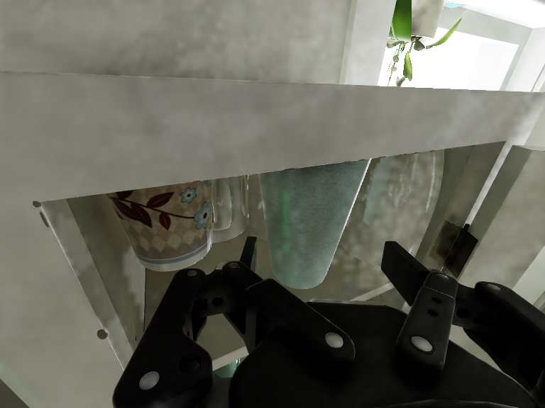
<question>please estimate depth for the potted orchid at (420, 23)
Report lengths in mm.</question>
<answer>approx. 456 mm</answer>
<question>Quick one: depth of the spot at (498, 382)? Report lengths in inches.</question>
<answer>approx. 2.5 in</answer>
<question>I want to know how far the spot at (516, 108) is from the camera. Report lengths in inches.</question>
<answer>approx. 6.9 in</answer>
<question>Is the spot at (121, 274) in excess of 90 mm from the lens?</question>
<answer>yes</answer>
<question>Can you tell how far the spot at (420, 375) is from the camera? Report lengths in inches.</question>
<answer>approx. 2.5 in</answer>
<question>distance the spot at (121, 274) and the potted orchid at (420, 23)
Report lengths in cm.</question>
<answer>approx. 65.9 cm</answer>
